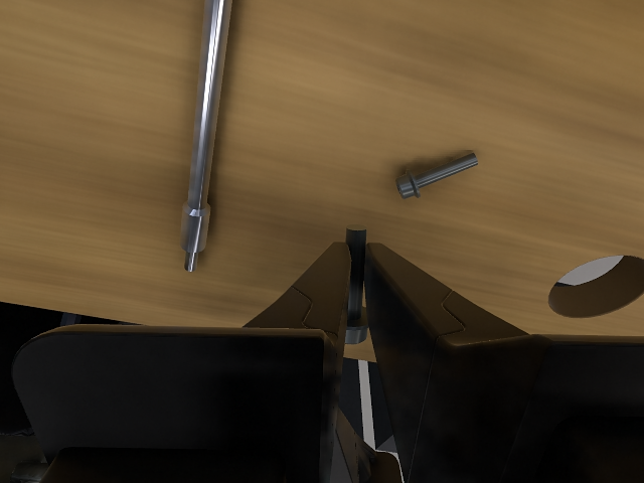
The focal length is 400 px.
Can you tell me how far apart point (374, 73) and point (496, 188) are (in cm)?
7.7

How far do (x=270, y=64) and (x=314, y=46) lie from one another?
0.055 ft

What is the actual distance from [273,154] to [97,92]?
6.8cm

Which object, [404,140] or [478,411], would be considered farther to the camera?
[404,140]

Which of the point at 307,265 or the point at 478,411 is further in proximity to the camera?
the point at 307,265

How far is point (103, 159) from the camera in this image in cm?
16.7

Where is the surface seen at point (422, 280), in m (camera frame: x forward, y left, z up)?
(0.080, -0.020, -0.008)

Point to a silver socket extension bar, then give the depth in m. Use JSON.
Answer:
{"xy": [219, 30], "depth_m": 0.124}

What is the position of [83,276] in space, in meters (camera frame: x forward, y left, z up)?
(0.216, 0.130, -0.019)

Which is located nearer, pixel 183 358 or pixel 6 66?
pixel 183 358

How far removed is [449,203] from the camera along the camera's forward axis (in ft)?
0.595

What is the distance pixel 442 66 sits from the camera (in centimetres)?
14.1

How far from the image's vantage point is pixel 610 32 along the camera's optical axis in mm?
133

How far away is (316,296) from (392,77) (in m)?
0.103

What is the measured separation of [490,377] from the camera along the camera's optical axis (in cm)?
4.5

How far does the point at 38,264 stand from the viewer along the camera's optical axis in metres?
0.209

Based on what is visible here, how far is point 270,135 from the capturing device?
0.521ft

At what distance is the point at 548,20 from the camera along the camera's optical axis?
13.1 cm
